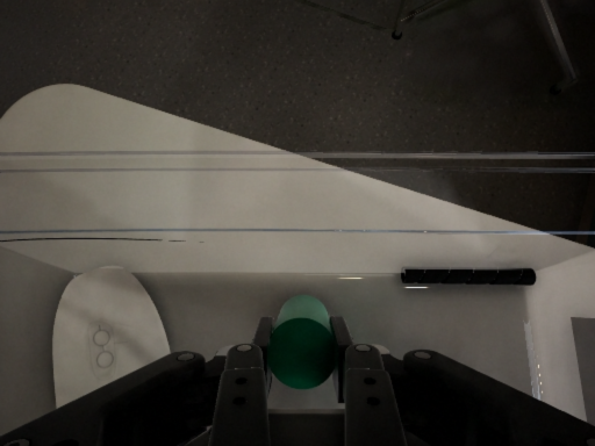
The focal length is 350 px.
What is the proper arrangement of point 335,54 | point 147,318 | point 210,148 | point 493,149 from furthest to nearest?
point 335,54 → point 493,149 → point 210,148 → point 147,318

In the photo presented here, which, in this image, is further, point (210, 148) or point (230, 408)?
point (210, 148)

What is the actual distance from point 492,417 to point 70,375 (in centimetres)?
20.3

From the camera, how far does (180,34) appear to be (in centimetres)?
108.9

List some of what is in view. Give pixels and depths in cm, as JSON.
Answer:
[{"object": "green cylinder", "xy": [300, 347], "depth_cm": 13.9}]

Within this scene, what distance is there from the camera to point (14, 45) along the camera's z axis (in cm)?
108.2

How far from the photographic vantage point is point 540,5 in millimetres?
973

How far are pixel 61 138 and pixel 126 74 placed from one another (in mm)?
989

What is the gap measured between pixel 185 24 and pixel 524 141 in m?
1.09

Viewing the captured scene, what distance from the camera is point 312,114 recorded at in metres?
1.03

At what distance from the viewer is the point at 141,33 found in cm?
109.0

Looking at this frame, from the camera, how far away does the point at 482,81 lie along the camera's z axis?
41.39 inches

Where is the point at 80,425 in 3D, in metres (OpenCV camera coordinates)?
(-0.048, 0.045, 0.077)

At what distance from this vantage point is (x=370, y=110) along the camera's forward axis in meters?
1.03

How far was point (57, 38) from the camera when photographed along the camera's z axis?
3.566 ft

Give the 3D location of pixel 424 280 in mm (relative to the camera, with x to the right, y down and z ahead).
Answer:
(73, 33, 199)

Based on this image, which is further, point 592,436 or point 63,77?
point 63,77

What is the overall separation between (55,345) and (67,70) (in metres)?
1.17
